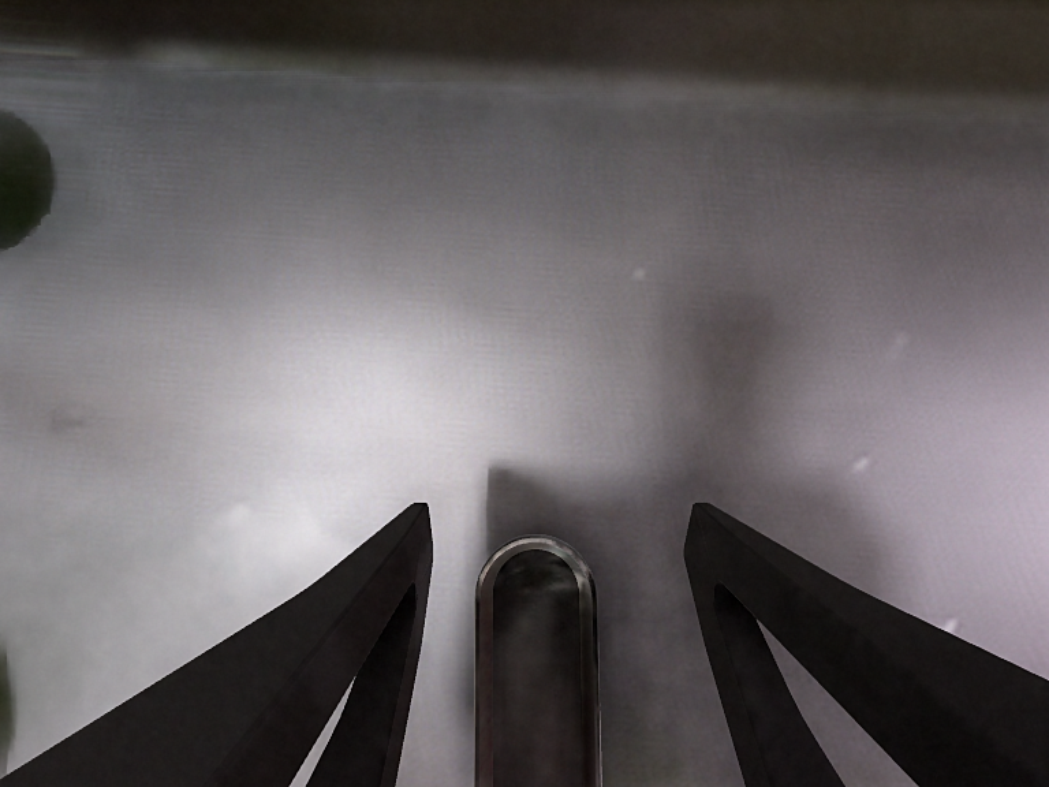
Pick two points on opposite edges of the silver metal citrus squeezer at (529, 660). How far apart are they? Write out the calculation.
Real size ≈ 2.7 cm
Edge pixels: (474, 660), (599, 660)
Size in the image = 599 - 474 = 125 px
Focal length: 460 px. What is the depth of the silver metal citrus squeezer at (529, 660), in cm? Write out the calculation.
Distance = focal length · real size / size in the image = 460 · 2.7 / 125 = 9.9 cm
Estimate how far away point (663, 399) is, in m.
0.13
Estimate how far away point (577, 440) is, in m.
0.13
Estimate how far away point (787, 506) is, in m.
0.13
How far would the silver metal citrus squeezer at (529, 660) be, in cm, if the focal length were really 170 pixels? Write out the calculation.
Distance = focal length · real size / size in the image = 170 · 2.7 / 125 = 3.7 cm
